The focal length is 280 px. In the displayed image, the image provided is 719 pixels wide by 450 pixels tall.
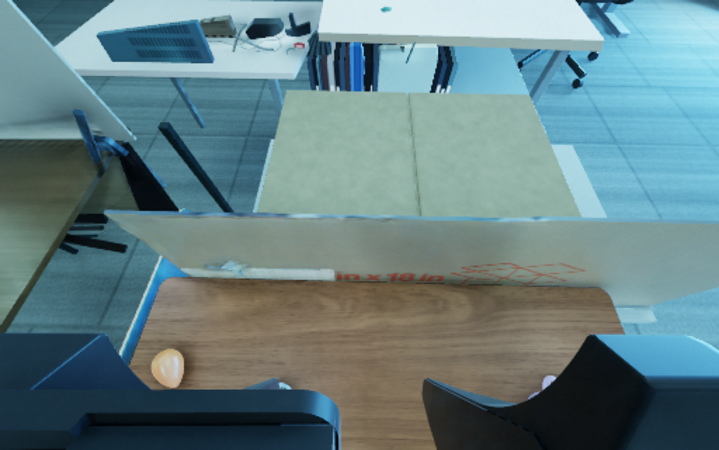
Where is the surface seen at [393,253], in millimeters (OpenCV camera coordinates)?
(40, 33, 321)

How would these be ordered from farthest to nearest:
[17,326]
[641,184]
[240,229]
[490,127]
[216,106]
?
[216,106] > [641,184] > [17,326] > [490,127] > [240,229]

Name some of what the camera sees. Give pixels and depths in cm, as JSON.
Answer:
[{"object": "flattened carton", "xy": [278, 242], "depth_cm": 30.2}, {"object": "egg", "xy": [173, 370], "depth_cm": 32.2}]

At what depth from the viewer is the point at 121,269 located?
45.06 inches

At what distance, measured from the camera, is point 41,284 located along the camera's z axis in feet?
3.646

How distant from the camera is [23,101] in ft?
1.601

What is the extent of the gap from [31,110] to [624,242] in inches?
36.05

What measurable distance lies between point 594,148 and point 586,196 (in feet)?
3.957

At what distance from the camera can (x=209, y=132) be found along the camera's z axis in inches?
60.41

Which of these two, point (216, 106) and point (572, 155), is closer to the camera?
point (572, 155)

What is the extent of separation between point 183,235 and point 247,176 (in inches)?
46.45

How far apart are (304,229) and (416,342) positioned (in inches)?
8.39

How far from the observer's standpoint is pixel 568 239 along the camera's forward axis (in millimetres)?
281

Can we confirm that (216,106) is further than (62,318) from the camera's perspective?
Yes

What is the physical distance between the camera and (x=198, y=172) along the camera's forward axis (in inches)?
28.68

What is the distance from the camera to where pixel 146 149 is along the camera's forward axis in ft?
4.826

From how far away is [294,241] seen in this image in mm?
299

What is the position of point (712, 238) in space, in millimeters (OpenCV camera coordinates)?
(343, 13, 271)
